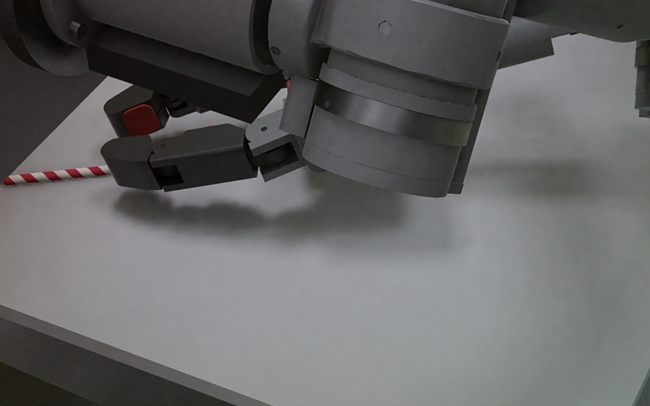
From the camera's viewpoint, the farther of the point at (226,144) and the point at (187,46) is the point at (226,144).
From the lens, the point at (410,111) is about 75 cm away.
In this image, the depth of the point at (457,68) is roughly 74 cm.
